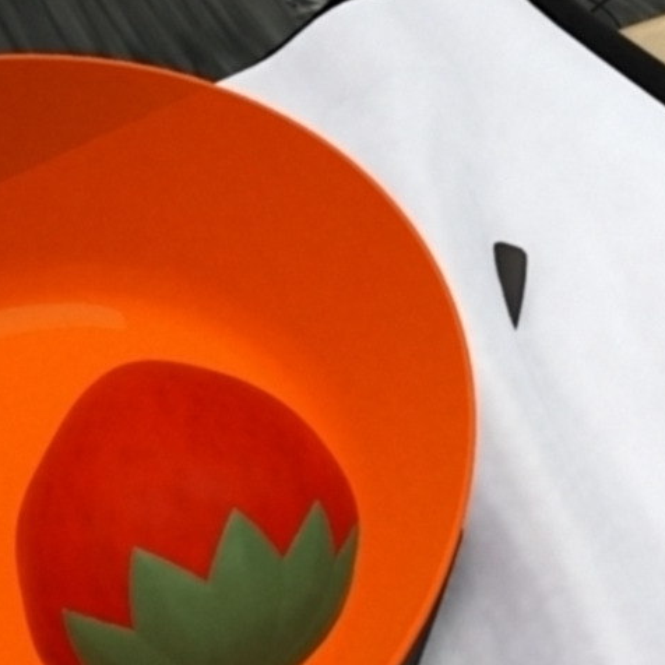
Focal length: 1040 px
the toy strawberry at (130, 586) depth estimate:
4.9 inches.
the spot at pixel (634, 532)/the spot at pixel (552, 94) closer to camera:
The spot at pixel (634, 532).
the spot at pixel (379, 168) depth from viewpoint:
8.3 inches.
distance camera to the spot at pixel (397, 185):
8.1 inches.
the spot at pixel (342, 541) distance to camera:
5.4 inches.
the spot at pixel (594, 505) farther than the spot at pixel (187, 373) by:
1.1 inches.
